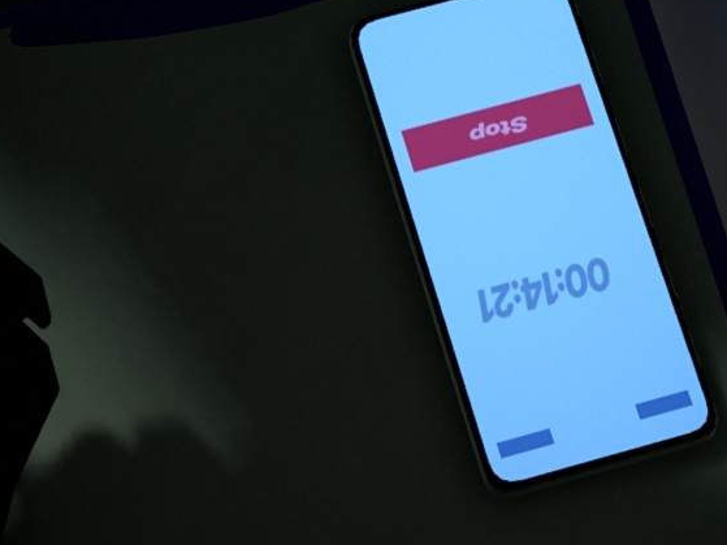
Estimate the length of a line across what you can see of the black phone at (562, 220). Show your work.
True size ~ 7.3 cm
Opposite edges: (417, 266), (642, 196)
Apparent size = sqrt((642 - 417)**2 + (266 - 196)**2) = 236 px
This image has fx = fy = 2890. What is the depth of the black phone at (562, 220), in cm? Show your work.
Depth = focal length * true size / apparent size = 2890 * 7.3 / 236 = 89.4 cm
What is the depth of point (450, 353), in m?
0.875
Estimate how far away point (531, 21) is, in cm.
91.9
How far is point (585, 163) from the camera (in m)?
0.900
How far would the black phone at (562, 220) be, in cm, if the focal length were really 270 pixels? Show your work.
Depth = focal length * true size / apparent size = 270 * 7.3 / 236 = 8.4 cm
